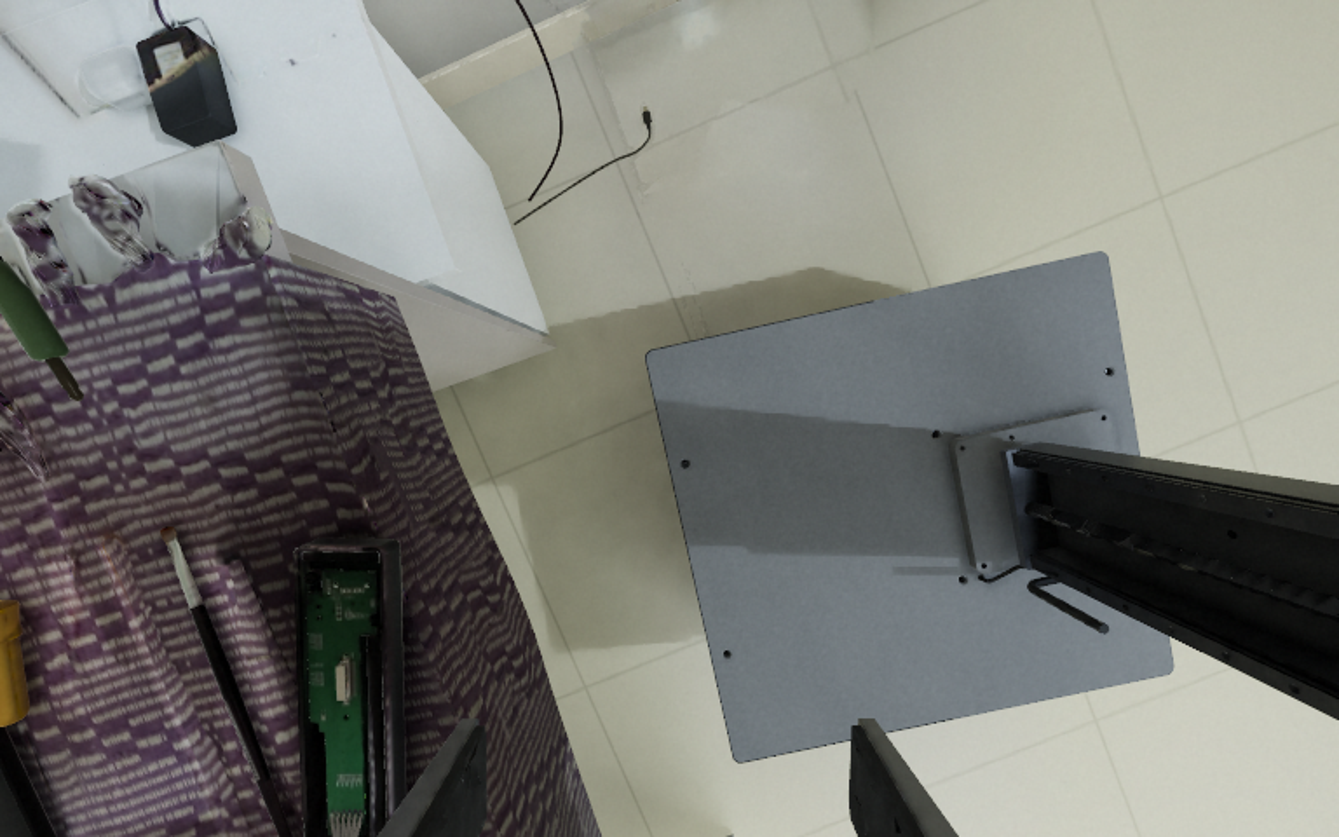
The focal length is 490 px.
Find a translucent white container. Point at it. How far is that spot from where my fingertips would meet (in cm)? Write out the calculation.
Where the fingertips would meet: at (668, 770), depth ≈ 12.0 cm
Translucent white container: at (114, 84), depth ≈ 41.0 cm
Ahead = object depth - fingertip depth = 41.0 - 12.0 = 29.0 cm
Right of the fingertips ≈ -46.1 cm
Down from the fingertips ≈ -36.2 cm
Total distance = √(ahead² + right² + down²) = √(29.0² + (-46.1)² + (-36.2)²) = 65.4 cm
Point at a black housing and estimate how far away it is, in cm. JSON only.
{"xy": [349, 790], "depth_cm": 20.9}
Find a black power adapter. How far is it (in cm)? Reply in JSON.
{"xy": [173, 70], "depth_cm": 40.7}
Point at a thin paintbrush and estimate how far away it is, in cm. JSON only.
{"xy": [236, 707], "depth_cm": 21.6}
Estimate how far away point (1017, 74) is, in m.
0.90
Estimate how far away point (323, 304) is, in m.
0.23
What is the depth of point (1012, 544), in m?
0.60
